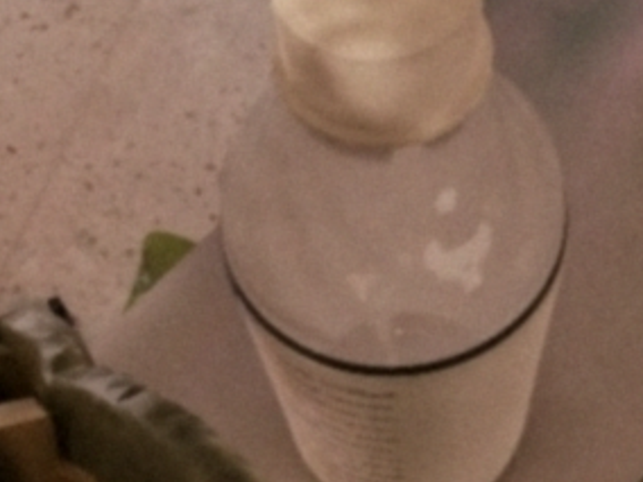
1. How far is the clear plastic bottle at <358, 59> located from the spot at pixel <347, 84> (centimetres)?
0.6 cm.
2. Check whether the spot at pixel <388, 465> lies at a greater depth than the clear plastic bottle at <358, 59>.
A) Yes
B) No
A
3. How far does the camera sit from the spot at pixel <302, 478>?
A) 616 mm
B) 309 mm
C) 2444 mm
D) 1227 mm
B
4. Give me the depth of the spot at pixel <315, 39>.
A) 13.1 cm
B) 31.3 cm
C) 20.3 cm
A
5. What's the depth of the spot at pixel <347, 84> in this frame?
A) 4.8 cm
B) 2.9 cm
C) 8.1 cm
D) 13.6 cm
D
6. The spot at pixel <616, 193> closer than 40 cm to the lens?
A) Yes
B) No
A
